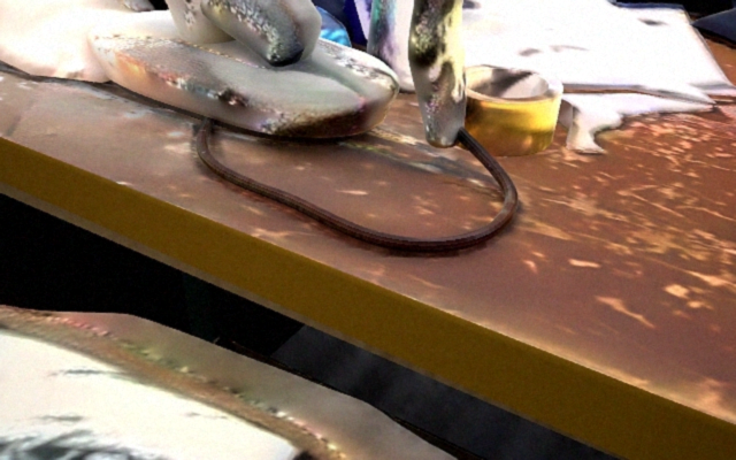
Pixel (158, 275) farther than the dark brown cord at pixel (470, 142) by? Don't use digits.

Sixty-four centimetres.

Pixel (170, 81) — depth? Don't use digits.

Fifty centimetres.

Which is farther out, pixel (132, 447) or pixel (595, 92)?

Pixel (595, 92).

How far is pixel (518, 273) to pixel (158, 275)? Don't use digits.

Eighty-three centimetres.

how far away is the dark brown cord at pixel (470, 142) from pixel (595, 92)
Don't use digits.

Nineteen centimetres.

